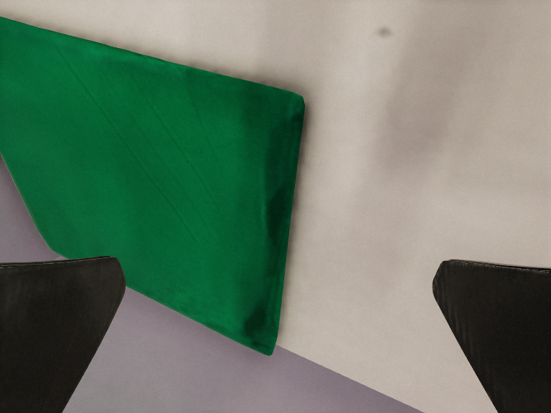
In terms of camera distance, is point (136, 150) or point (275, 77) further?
point (136, 150)

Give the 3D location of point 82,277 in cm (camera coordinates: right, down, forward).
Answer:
(-4.4, 1.6, 6.9)

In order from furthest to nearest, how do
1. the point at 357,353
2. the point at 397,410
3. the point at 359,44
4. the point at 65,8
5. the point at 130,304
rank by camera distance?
the point at 130,304
the point at 397,410
the point at 357,353
the point at 65,8
the point at 359,44

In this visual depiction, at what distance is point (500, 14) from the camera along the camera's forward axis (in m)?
0.095

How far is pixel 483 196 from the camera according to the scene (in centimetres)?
12.3

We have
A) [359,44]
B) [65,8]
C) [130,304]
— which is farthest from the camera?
[130,304]

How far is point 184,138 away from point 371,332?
0.501 feet

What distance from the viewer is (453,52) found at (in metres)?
0.104

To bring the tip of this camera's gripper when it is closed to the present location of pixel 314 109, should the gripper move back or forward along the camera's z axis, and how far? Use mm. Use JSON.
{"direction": "forward", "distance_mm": 48}

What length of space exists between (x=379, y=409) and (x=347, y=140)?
0.724 ft

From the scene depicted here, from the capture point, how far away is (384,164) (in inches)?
5.16

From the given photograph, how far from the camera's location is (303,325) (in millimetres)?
204

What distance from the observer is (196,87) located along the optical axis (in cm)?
13.7

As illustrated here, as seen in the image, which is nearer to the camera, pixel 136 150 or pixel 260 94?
pixel 260 94

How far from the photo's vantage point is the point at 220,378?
9.49 inches

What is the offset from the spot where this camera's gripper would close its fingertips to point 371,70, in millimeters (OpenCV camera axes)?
(35, -64, 33)

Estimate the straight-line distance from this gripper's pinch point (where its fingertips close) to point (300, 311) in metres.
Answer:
0.129

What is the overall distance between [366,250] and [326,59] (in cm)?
9.2

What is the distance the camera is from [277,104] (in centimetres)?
12.7

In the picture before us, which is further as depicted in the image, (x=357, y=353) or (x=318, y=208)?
(x=357, y=353)

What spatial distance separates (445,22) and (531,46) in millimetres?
27

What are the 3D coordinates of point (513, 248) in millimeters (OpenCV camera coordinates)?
(99, 18, 129)

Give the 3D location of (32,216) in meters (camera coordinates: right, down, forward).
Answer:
(-0.196, 0.008, 0.248)

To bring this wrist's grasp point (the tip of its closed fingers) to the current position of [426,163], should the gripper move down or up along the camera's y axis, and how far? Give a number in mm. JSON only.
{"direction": "up", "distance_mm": 31}

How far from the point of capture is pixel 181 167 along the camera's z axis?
16.3 cm

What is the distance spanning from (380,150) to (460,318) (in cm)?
7.4

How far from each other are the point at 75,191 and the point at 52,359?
179mm
